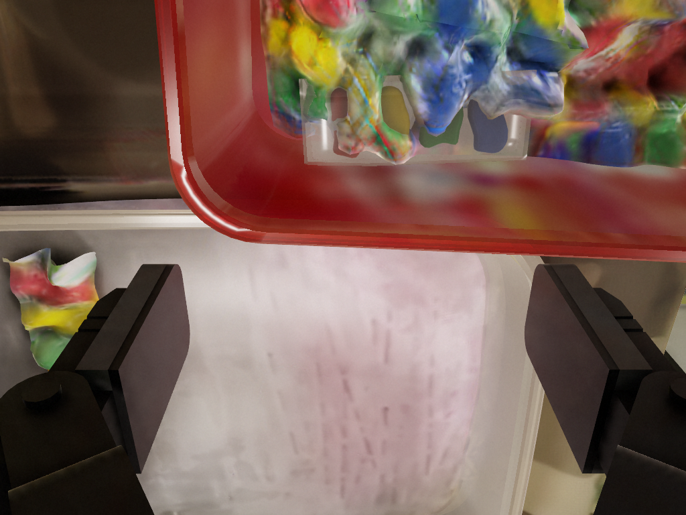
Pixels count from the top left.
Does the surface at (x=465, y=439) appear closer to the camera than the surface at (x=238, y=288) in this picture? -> No
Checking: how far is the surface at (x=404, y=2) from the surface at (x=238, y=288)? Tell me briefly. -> 11.9 centimetres
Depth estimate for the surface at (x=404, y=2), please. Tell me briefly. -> Approximately 16.3 centimetres.
